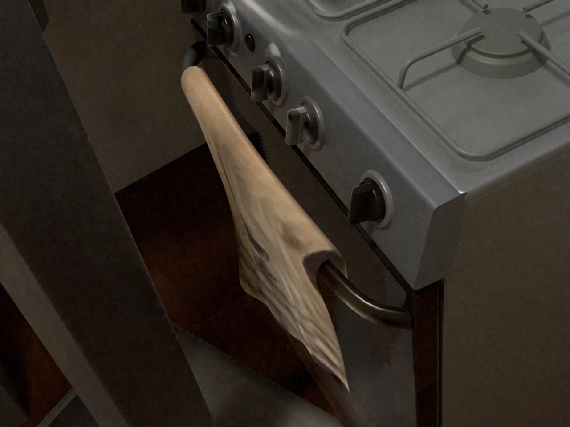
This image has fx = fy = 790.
(1) Of the spot at (190, 148) and the beige towel at (265, 205), which has the smaller depth?
Solution: the beige towel at (265, 205)
(2) Which has more distance from the camera: the gas stove knob at (306, 120) or the spot at (169, 57)?
Solution: the spot at (169, 57)
(3) Which of the spot at (345, 361) and the spot at (176, 56) is at the front, depth-wise?
Solution: the spot at (345, 361)
(4) Find the real distance, not the image one, between the spot at (309, 117) and the spot at (176, 56).
Solution: about 1.16 metres
(5) I'd like the distance from the camera to the spot at (128, 163).
Solution: about 1.94 metres
